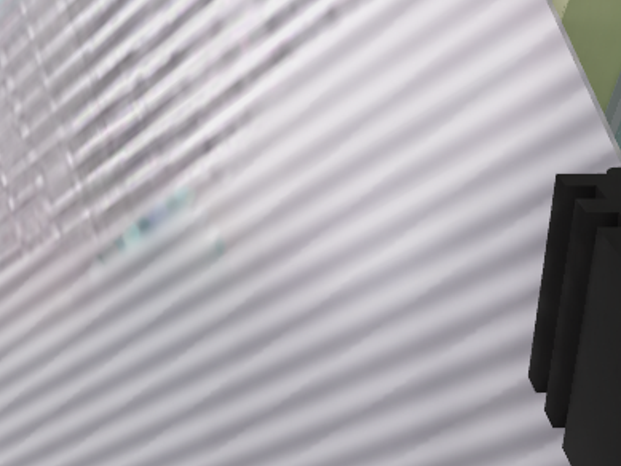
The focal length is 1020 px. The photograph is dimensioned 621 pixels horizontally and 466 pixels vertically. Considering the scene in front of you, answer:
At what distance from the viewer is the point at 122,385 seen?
0.497 feet

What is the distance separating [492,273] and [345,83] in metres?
0.029

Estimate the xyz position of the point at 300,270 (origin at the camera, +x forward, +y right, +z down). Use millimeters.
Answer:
(129, -1, 5)

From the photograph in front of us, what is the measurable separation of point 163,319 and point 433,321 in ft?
0.145

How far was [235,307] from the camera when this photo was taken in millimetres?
137

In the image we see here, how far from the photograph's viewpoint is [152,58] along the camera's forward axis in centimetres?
14.4

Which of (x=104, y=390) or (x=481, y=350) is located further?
(x=104, y=390)

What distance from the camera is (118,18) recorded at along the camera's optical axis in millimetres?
148

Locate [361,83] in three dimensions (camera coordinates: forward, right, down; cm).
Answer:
(12.2, 0.6, -1.8)

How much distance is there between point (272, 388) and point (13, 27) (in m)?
0.076

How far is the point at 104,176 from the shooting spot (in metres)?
0.152

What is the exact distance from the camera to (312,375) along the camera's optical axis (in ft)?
0.424

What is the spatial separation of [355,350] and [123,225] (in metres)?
0.044

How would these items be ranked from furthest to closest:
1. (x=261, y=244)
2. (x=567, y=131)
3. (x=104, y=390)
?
(x=104, y=390), (x=261, y=244), (x=567, y=131)

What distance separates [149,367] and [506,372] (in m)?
0.057

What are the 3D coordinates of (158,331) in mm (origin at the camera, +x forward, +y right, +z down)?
(146, -22, 14)

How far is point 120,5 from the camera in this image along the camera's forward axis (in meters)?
0.148

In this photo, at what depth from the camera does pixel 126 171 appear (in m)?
0.149

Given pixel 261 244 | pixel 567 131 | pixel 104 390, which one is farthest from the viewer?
pixel 104 390

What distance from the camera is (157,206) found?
0.145m

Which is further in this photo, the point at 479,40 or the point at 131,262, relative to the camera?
the point at 131,262

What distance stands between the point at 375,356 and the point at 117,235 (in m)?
0.048

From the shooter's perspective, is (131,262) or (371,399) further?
(131,262)
